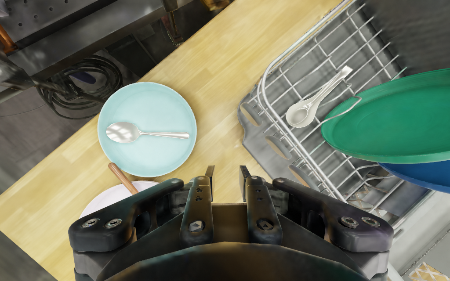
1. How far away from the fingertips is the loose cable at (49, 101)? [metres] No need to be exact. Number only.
0.40
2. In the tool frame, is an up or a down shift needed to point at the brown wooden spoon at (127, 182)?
down
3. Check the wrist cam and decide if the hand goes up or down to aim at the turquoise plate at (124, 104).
up
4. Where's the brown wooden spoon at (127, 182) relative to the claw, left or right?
left
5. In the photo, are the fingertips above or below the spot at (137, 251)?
above
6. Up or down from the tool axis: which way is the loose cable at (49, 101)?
up
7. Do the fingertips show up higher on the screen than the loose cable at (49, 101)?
no
